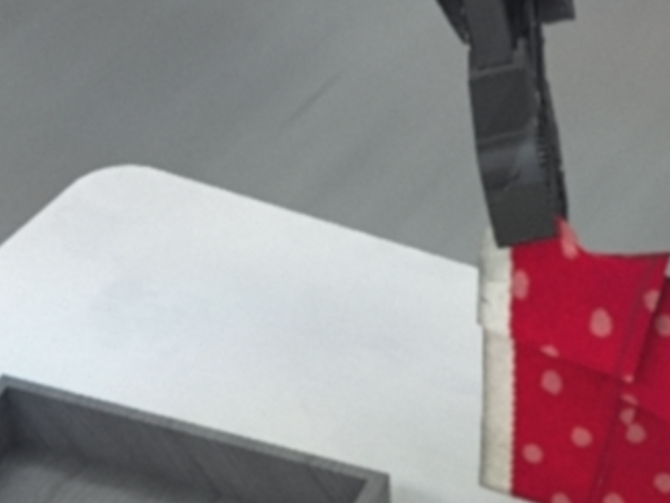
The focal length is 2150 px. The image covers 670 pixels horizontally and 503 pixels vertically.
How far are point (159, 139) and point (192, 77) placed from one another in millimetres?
150

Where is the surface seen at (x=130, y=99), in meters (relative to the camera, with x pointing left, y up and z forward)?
(0.267, 0.199, 2.821)

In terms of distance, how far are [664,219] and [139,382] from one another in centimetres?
145.8

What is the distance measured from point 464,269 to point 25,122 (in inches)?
63.38

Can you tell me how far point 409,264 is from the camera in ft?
4.155

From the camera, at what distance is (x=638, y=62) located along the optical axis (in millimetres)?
2840

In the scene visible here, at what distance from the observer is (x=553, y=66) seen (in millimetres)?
2841

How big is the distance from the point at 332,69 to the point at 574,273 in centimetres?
198.9

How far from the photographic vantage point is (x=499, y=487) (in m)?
0.937

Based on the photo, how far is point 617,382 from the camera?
2.913 ft

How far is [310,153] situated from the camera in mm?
2702

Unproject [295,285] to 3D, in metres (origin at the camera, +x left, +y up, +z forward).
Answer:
(0.023, -0.020, 1.255)

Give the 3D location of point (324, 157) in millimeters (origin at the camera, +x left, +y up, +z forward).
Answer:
(13, 118, 2693)

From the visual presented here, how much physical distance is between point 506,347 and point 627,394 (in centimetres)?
5.6

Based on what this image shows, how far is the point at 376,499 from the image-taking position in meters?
1.047

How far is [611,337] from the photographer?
2.903ft

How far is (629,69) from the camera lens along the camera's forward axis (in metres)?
2.829
